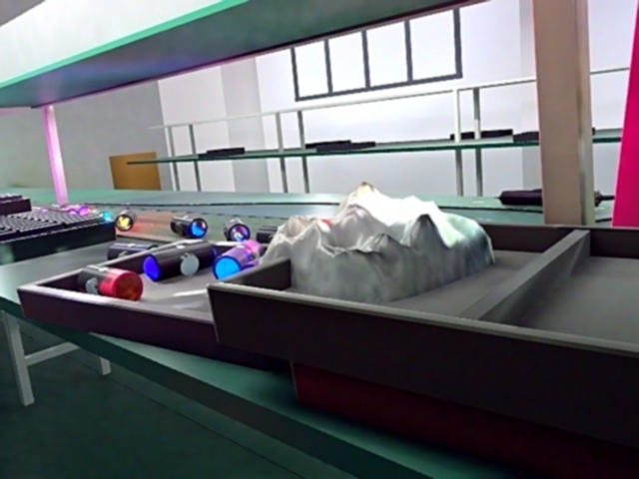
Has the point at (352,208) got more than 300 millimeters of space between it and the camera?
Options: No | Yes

Yes

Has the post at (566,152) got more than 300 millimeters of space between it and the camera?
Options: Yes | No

Yes

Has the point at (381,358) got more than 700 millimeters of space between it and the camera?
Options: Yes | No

No

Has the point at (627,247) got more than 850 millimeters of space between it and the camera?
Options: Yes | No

No

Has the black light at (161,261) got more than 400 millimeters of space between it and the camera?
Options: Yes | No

Yes

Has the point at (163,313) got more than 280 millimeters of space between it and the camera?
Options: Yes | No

Yes

